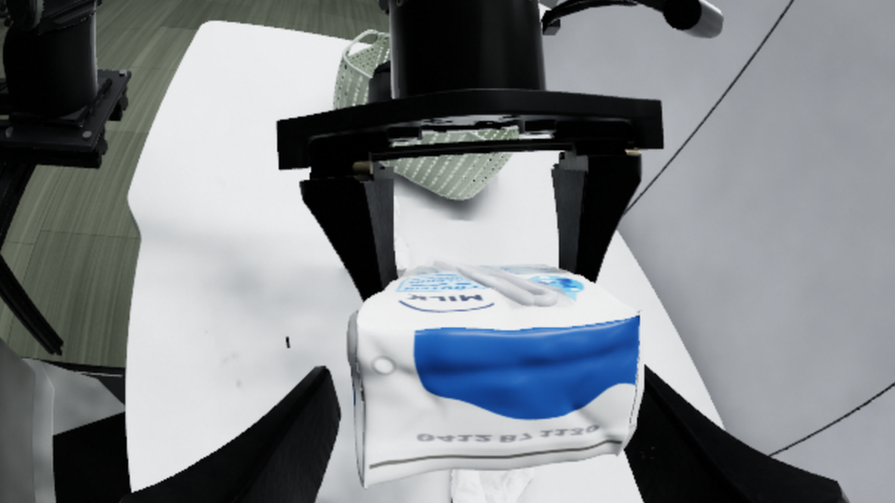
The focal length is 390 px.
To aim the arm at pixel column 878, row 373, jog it 407 millimeters right and 134 millimeters down.
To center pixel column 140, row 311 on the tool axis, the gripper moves 228 millimeters left and 43 millimeters down.
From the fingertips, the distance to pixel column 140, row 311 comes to 247 millimeters.
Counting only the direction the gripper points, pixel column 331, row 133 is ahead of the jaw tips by 50 millimeters.
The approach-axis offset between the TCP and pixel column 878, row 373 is 71 millimeters.
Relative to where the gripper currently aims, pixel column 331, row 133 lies 51 millimeters left and 67 millimeters up.
